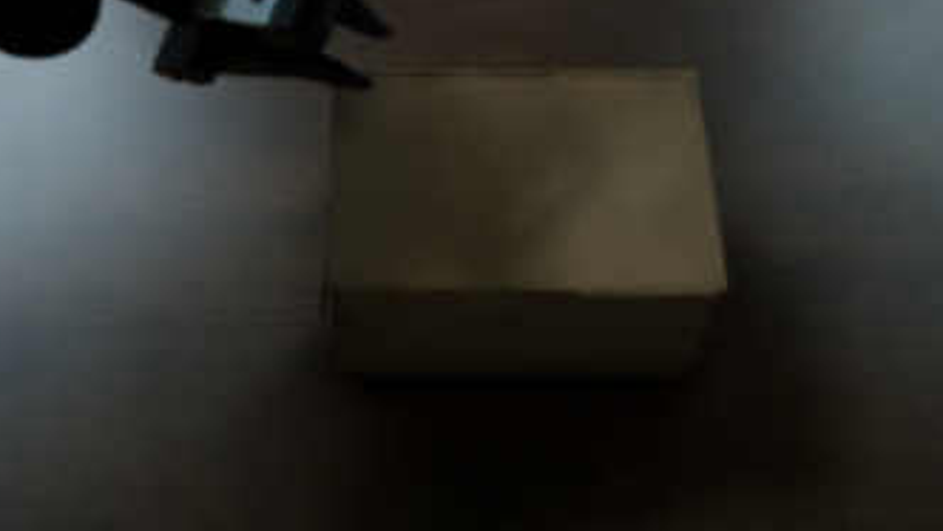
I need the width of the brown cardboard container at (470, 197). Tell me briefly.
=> Somewhere near 19.5 centimetres.
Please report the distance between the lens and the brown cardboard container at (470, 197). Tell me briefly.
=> It's roughly 68.5 centimetres from the lens.
